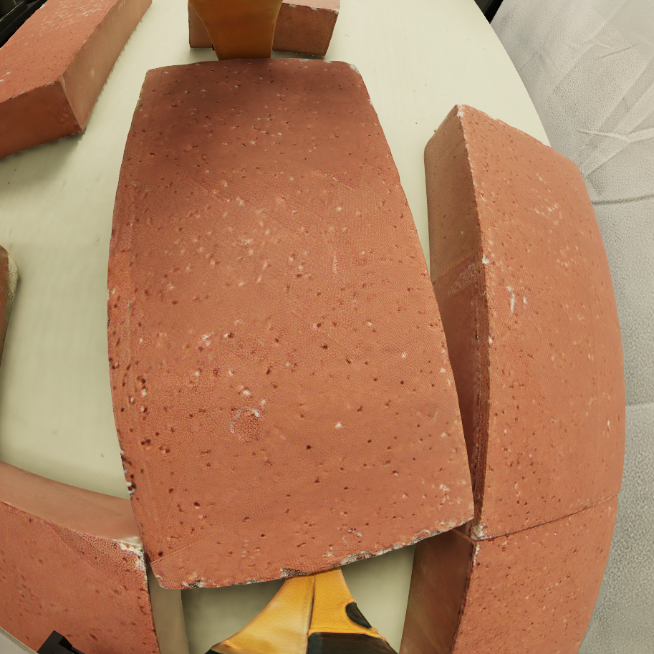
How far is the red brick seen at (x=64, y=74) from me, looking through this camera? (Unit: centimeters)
11.3 cm.
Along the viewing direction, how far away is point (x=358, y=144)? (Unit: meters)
0.132 m.
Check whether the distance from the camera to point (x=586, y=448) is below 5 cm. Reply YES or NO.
NO.
